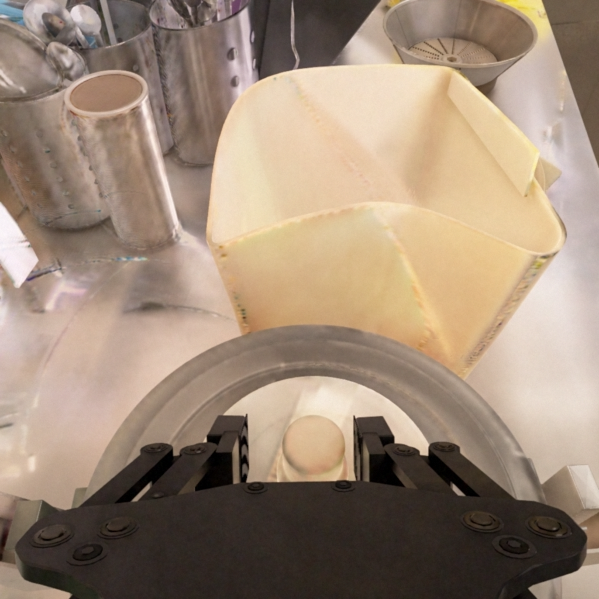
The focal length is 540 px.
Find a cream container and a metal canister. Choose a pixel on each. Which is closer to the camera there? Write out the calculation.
Cream container: at (306, 225), depth: about 25.3 cm
Metal canister: at (102, 103), depth: about 40.6 cm
Comparison: 25.3 < 40.6
Closer to the camera: cream container
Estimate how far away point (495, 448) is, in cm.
20.7
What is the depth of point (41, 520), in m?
0.091
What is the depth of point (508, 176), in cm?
28.6
